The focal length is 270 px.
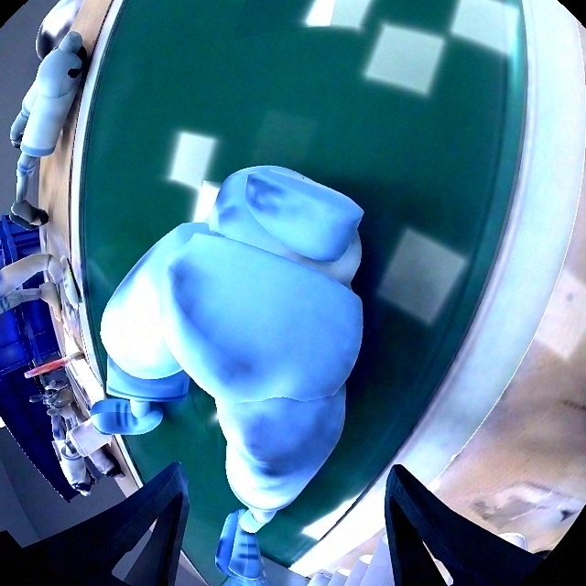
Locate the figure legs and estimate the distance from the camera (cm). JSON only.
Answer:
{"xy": [193, 298], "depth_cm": 8.2}

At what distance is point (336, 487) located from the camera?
0.598ft

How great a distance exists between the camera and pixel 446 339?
11.9 centimetres

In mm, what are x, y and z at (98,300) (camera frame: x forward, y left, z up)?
(301, 262, -10)

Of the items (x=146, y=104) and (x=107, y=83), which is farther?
(x=107, y=83)

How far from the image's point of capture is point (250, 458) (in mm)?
100

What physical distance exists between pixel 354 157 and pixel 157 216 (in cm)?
15.9

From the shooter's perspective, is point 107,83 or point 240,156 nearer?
point 240,156

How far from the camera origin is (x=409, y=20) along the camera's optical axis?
0.079m

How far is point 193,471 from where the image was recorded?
305 millimetres

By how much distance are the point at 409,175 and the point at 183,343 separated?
0.116 meters

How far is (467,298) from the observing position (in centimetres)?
10.9

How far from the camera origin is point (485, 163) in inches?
3.51

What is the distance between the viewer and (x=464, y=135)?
90mm

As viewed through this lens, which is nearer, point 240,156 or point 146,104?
point 240,156

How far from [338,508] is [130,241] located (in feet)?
1.034

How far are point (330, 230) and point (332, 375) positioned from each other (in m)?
0.048

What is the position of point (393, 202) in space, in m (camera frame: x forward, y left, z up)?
(0.115, -0.046, 0.042)
